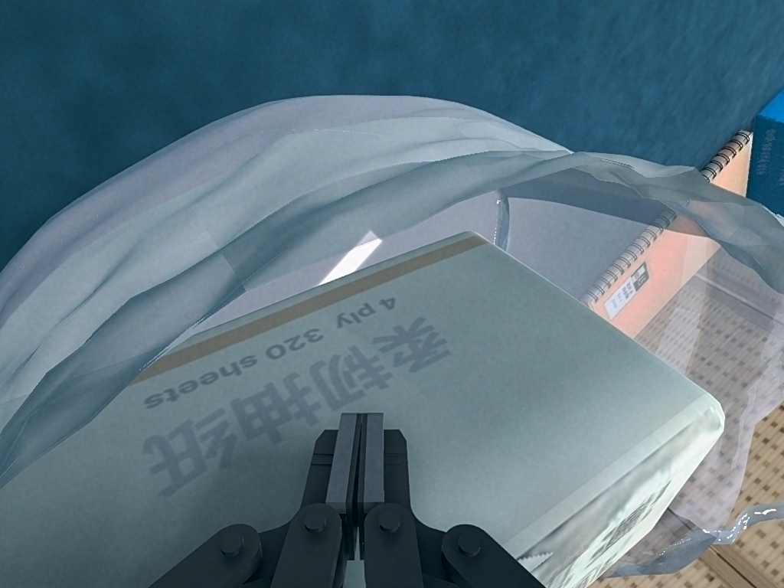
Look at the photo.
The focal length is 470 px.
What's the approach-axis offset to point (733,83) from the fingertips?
30.1 centimeters
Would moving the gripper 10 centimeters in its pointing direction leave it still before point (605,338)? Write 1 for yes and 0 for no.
0
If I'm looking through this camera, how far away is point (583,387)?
19.6 centimeters
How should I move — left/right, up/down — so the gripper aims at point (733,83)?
right: 28.3 centimeters / up: 9.9 centimeters
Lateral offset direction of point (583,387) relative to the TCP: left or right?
right
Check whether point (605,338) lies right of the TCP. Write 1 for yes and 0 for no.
1
